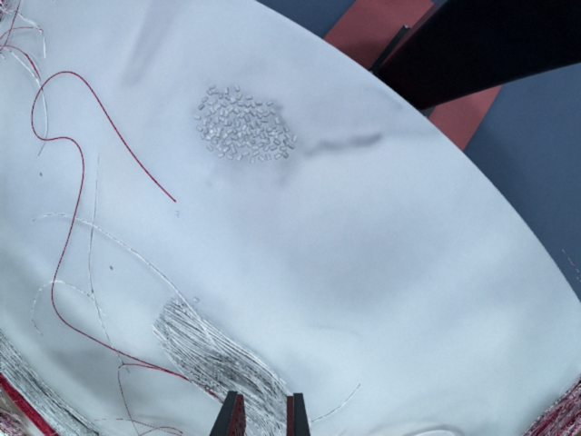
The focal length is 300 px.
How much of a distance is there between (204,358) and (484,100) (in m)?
0.881

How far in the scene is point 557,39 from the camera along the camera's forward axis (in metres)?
0.190

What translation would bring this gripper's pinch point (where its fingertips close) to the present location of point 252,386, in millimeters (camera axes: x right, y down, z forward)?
(-17, 33, 78)

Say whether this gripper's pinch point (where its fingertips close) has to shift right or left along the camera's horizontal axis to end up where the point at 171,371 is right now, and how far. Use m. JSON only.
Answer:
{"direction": "left", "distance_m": 0.084}

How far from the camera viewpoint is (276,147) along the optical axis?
17.0 cm

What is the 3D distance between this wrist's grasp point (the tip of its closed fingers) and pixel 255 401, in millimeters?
79

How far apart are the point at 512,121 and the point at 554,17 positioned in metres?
0.684

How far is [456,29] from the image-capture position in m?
0.318

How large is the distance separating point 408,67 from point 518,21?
31.2 cm

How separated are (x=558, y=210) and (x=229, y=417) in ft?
3.900

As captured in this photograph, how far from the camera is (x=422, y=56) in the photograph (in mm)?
448

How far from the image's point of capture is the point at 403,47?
18.61 inches

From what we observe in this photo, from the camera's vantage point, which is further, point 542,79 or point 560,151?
point 560,151

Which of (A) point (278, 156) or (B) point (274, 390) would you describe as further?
(B) point (274, 390)

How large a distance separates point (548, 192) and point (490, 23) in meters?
0.818

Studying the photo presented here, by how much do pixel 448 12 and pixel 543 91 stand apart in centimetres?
76.0

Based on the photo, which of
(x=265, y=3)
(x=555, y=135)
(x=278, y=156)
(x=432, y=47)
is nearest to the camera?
(x=278, y=156)

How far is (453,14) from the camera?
0.294 meters

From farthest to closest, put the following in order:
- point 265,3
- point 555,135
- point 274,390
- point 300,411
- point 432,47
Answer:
point 555,135 > point 265,3 > point 432,47 > point 274,390 > point 300,411

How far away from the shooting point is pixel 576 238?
77.9 centimetres

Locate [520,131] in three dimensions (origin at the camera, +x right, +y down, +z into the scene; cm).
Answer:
(72.5, -27.3, 71.4)

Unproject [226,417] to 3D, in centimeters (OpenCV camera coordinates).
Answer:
(-2.8, 8.6, 10.6)

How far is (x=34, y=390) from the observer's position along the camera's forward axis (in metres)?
0.213

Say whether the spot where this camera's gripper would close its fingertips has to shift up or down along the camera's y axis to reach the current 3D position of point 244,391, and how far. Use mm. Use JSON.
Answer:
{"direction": "down", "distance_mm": 27}

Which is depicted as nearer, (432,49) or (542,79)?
(432,49)

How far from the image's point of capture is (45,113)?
166 millimetres

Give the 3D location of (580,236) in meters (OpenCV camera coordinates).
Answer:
(1.149, 0.074, 0.778)
